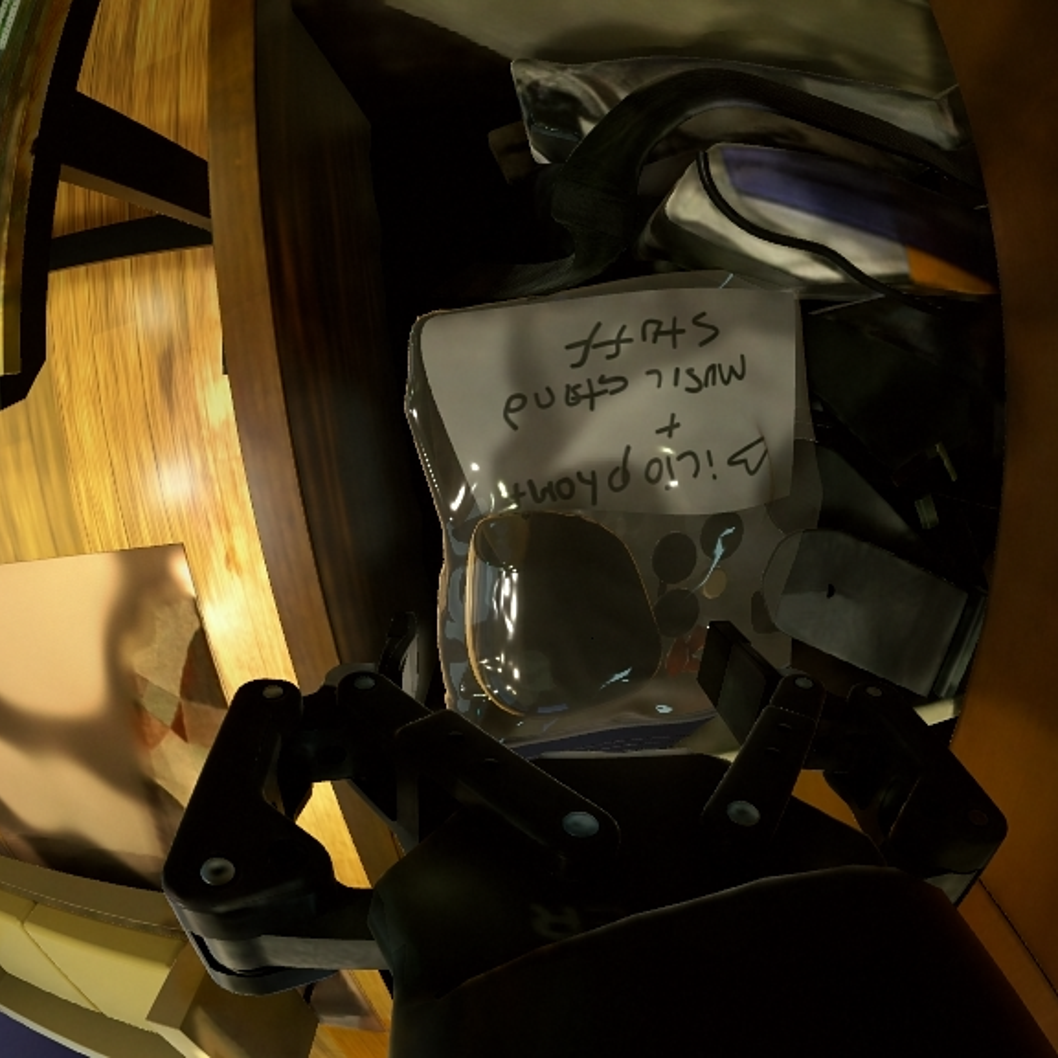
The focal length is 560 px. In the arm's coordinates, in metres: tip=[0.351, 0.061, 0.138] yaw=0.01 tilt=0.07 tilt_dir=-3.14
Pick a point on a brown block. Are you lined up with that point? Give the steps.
Brown block: pixel (517, 146)
Spot straight below the gripper: (551, 573)
Offset right in the image ≈ -0.024 m
Offset up in the image ≈ 0.178 m
Image right, in the arm's axes = (cos(yaw), sin(yaw)) = (cos(0.01), sin(0.01)) = (1.000, 0.010)
Image up, in the arm's axes = (-sin(yaw), cos(yaw)) = (-0.010, 1.000)
Move = offset right × image right + offset up × image up = -0.024 × (1.000, 0.010) + 0.178 × (-0.010, 1.000) = (-0.026, 0.178) m
Target = tip + move = (0.351, 0.061) + (-0.026, 0.178) = (0.325, 0.239) m
Distance to move = √((-0.026)² + 0.178²) = 0.180 m
Lined up (within 0.02 m)? 0.180 ≥ 0.02, so no
